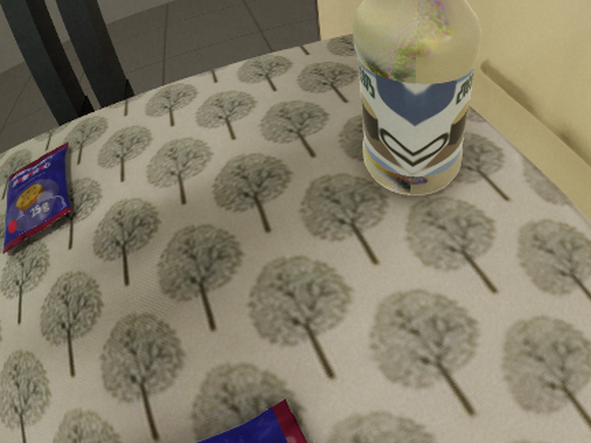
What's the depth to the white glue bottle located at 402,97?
156 mm
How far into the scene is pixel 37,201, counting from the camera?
242 mm
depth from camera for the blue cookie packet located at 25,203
243 mm
